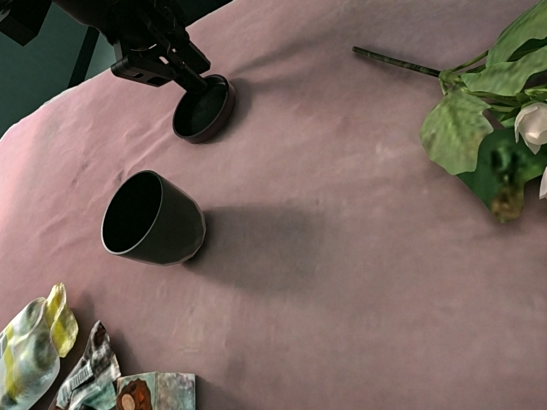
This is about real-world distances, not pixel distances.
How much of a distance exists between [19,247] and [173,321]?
370 millimetres

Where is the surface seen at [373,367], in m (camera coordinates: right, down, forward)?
(0.062, 0.100, 0.250)

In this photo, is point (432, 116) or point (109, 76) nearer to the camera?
point (432, 116)

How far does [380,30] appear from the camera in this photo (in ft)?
1.178

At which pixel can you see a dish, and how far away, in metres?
(211, 115), 0.445 metres

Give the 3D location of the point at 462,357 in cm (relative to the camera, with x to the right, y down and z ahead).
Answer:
(10.5, 8.5, 22.6)

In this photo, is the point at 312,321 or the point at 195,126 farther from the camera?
the point at 195,126

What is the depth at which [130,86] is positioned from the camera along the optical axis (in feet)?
1.962

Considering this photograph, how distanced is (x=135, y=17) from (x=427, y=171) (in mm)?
288

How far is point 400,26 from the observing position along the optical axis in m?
0.347

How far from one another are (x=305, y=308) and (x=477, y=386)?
0.384 ft

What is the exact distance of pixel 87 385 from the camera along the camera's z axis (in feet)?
1.201

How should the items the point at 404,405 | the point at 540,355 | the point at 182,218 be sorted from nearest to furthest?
the point at 540,355 < the point at 404,405 < the point at 182,218

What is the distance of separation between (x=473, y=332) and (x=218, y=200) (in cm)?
24.4

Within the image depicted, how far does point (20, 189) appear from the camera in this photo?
678 mm

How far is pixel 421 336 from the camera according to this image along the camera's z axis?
0.242 metres

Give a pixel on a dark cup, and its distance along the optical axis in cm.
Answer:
(134, 211), 38.4 cm

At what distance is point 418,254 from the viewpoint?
0.262 meters

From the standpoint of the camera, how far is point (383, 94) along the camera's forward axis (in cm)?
32.9
